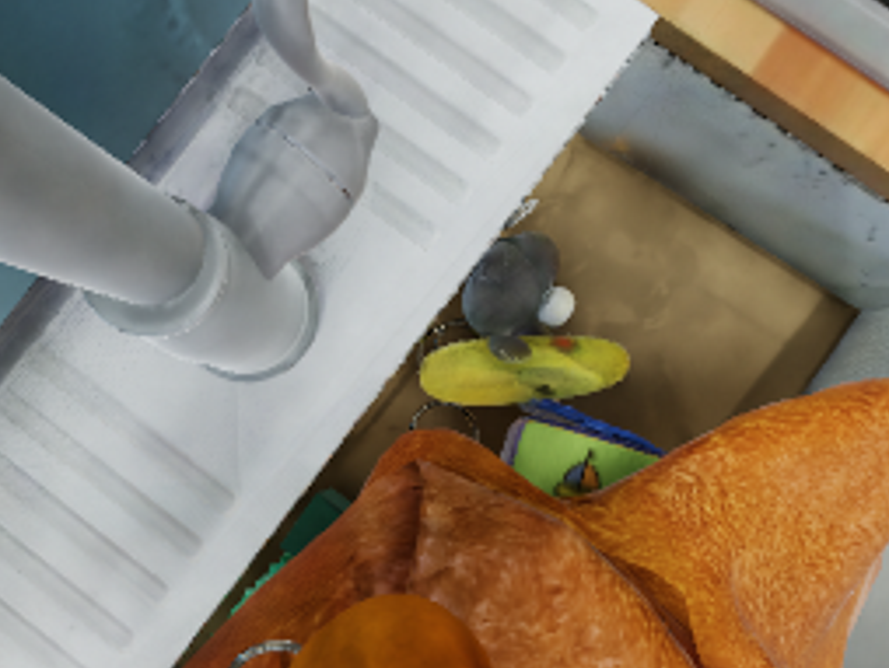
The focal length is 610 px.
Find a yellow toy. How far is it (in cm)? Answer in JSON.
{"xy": [463, 379], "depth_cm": 24.5}
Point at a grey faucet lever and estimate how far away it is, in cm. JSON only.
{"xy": [323, 152], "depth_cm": 14.3}
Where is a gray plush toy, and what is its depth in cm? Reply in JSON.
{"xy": [519, 271], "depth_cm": 24.6}
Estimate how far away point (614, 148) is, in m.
0.291
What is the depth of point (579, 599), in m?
0.163
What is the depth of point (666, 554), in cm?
16.8
